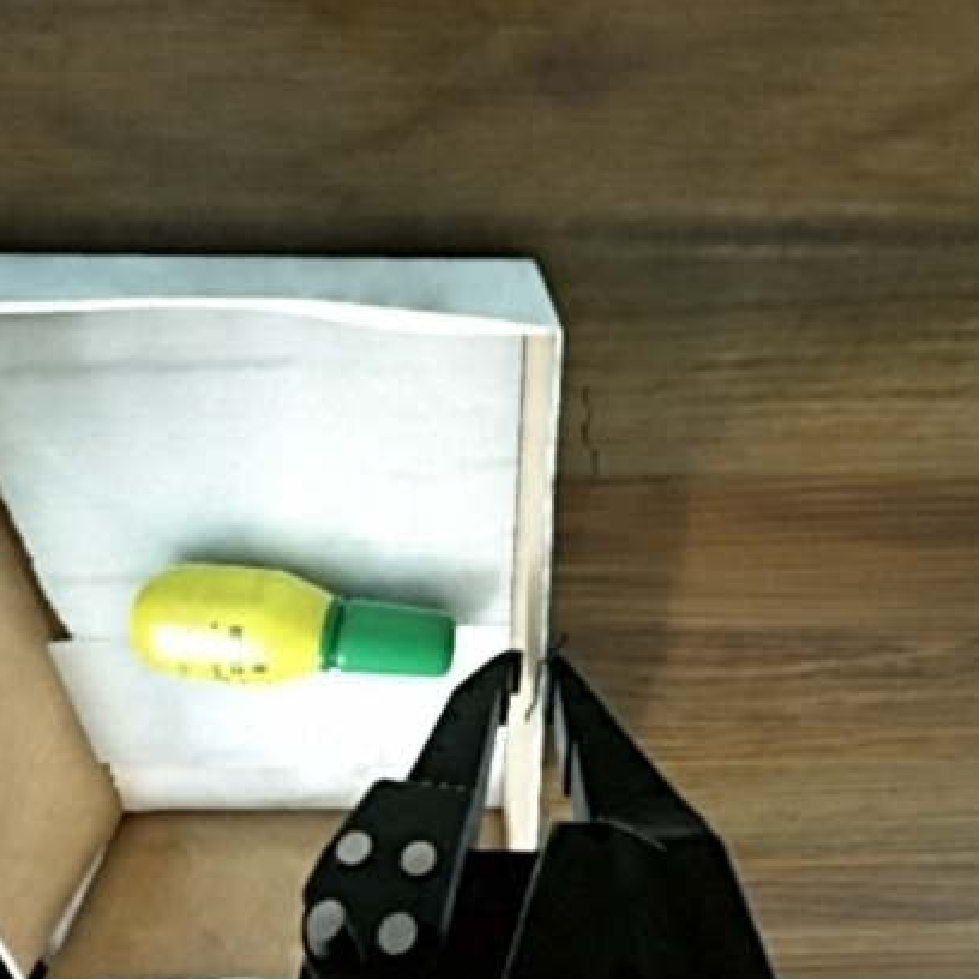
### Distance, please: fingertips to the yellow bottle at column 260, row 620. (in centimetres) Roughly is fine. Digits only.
7

